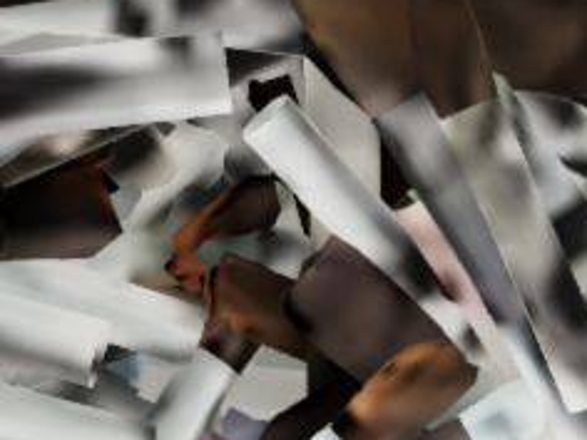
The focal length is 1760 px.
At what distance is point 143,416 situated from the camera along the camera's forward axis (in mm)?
106

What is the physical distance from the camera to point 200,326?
3.89 inches

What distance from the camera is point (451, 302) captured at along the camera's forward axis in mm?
100

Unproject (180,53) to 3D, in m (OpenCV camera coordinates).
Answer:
(-0.005, -0.008, 0.084)

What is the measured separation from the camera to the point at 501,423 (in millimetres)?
97

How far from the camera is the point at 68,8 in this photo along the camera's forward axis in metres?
0.09

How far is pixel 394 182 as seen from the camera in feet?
0.34

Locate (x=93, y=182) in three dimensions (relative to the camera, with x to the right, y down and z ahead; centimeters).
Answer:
(-1.1, -0.2, 9.9)

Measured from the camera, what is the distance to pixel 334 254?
99mm

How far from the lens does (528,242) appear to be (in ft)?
0.29

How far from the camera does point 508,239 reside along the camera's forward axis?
90mm
